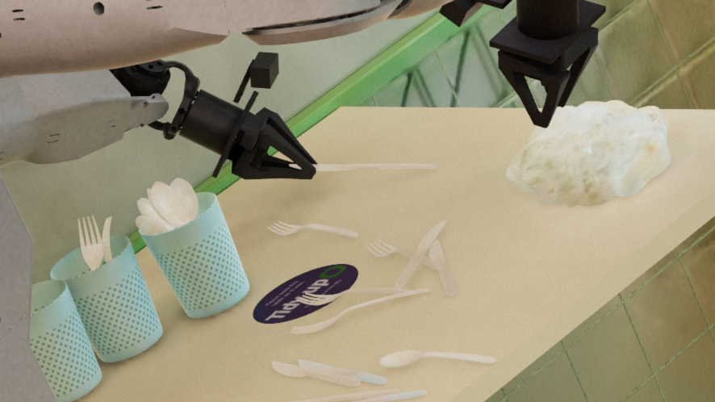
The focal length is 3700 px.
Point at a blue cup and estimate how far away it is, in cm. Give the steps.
Position in the image: (207, 261)
Opposite edges: (165, 277), (232, 239)
Apparent size = sqrt((232 - 165)^2 + (277 - 239)^2) = 77 px
Real size: about 8.2 cm
Depth = focal length * real size / apparent size = 3700 * 8.2 / 77 = 394.0 cm
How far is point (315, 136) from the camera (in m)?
4.369
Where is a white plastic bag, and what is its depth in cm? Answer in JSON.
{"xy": [597, 150], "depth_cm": 382.3}
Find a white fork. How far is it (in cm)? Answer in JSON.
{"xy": [332, 297], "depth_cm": 387.7}
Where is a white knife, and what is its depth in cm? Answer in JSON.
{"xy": [327, 166], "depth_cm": 412.6}
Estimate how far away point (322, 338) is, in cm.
379.2
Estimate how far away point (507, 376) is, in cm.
357.0
